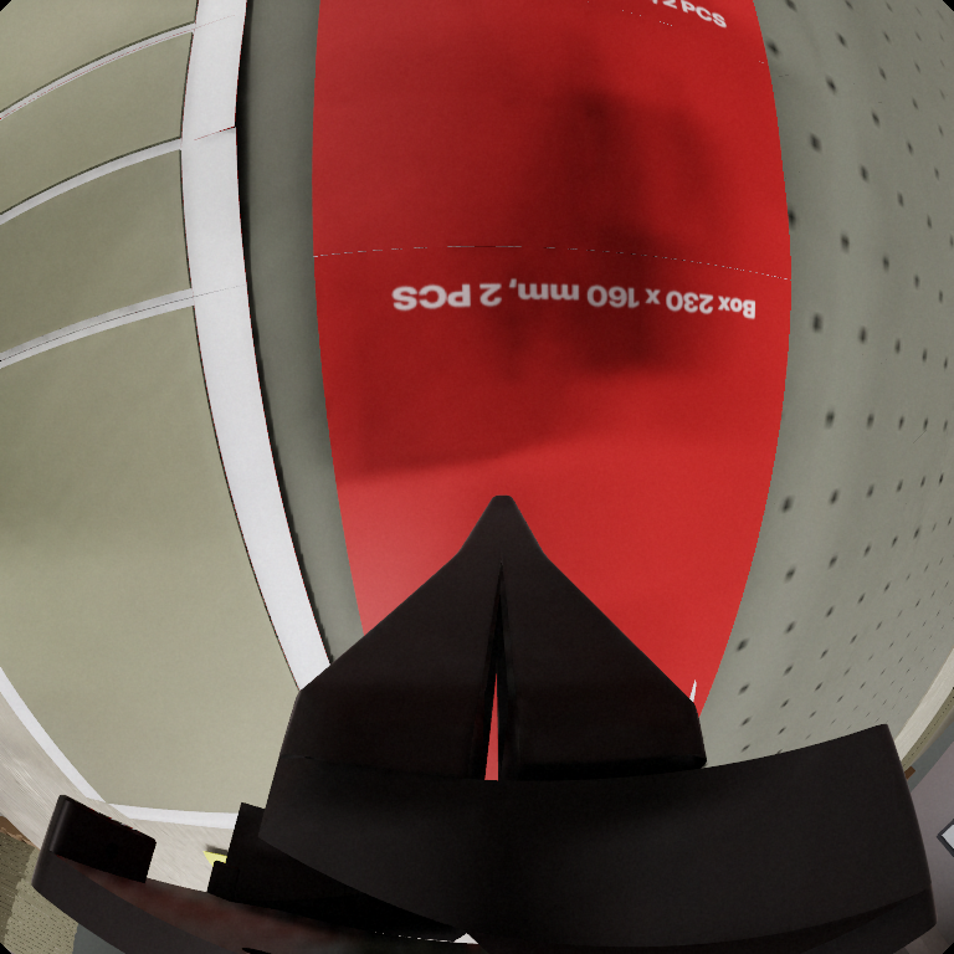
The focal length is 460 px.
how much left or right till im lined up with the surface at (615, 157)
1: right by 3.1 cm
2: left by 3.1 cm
1
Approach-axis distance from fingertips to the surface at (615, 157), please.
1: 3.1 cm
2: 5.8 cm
2
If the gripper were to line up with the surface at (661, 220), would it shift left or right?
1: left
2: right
2
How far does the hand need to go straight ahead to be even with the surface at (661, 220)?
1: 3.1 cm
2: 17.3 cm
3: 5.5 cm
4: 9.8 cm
3
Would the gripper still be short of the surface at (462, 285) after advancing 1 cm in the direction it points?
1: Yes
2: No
1
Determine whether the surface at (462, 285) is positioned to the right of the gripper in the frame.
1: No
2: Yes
1
